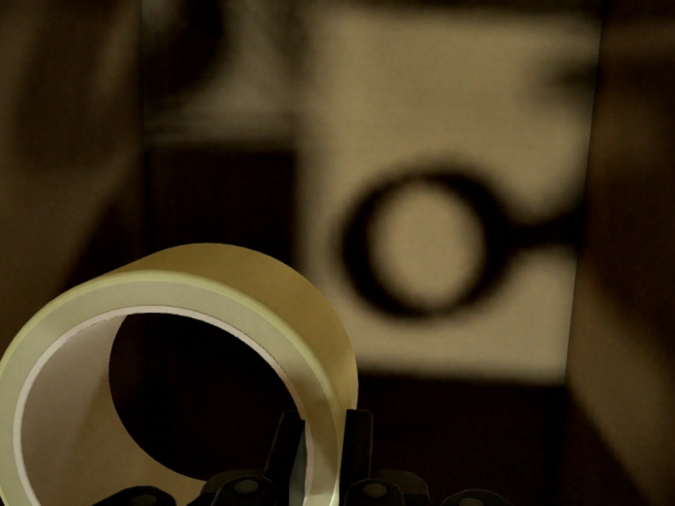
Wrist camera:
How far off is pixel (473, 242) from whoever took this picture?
roughly 36.7 cm
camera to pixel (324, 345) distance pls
roughly 16.3 cm
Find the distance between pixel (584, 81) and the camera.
roughly 34.6 cm
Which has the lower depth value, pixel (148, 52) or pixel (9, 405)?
pixel (9, 405)
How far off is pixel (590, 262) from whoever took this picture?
roughly 34.2 cm
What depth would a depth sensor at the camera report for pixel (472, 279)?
roughly 37.2 cm
